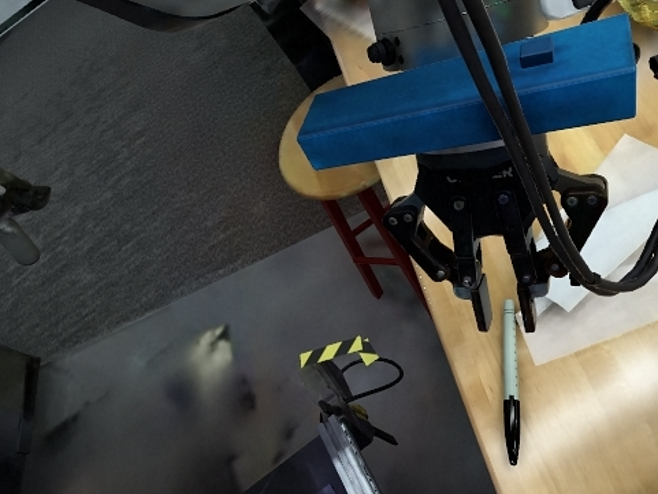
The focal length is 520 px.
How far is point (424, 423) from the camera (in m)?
1.403
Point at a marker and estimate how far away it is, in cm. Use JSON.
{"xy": [510, 359], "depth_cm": 44.1}
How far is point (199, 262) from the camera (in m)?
2.022
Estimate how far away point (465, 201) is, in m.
0.311
